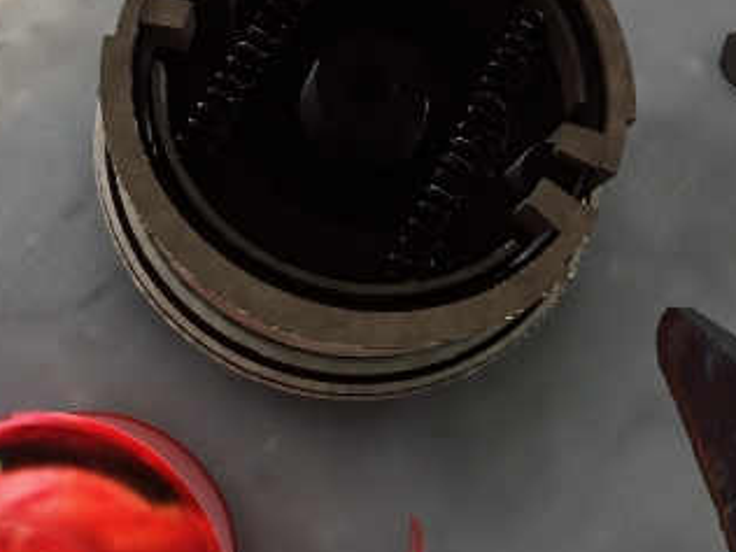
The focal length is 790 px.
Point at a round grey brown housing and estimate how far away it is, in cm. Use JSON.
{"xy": [420, 36], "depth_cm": 22.6}
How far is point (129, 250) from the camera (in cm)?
21.2
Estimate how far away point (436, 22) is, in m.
0.23
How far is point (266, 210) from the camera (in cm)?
18.3
